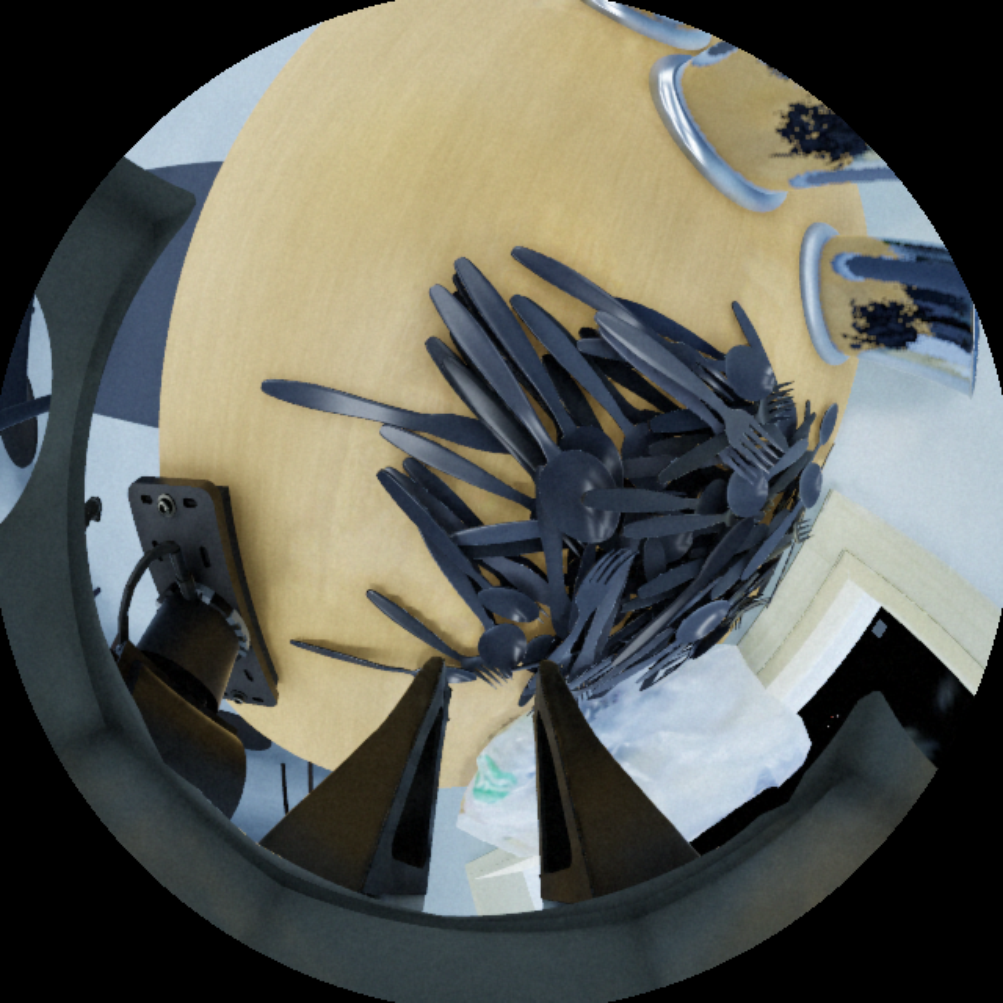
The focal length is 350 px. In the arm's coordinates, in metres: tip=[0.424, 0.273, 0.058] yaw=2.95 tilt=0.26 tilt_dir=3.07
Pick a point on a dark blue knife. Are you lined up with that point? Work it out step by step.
Dark blue knife: at (469, 427)
Going straight down, the gripper lands at: (447, 500)
Offset right in the image ≈ 0.013 m
Offset up in the image ≈ 0.041 m
Image right, in the arm's axes = (cos(yaw), sin(yaw)) = (cos(2.95), sin(2.95)) = (-0.982, 0.190)
Image up, in the arm's axes = (-sin(yaw), cos(yaw)) = (-0.190, -0.982)
Move = offset right * image right + offset up * image up = 0.013 * (-0.982, 0.190) + 0.041 * (-0.190, -0.982) = (-0.021, -0.038) m
Goal = tip + move = (0.424, 0.273) + (-0.021, -0.038) = (0.403, 0.235) m
Length of the move = sqrt((-0.021)^2 + (-0.038)^2) = 0.043 m
Lined up (within 0.02 m)? 0.043 >= 0.02, so no
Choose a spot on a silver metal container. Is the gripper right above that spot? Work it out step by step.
Silver metal container: at (843, 300)
Going straight down, the gripper lands at: (447, 500)
Offset right in the image ≈ 0.315 m
Offset up in the image ≈ 0.179 m
Image right, in the arm's axes = (cos(yaw), sin(yaw)) = (cos(2.95), sin(2.95)) = (-0.982, 0.190)
Image up, in the arm's axes = (-sin(yaw), cos(yaw)) = (-0.190, -0.982)
Move = offset right * image right + offset up * image up = 0.315 * (-0.982, 0.190) + 0.179 * (-0.190, -0.982) = (-0.343, -0.116) m
Goal = tip + move = (0.424, 0.273) + (-0.343, -0.116) = (0.081, 0.157) m
Length of the move = sqrt((-0.343)^2 + (-0.116)^2) = 0.362 m
Lined up (within 0.02 m)? 0.362 >= 0.02, so no
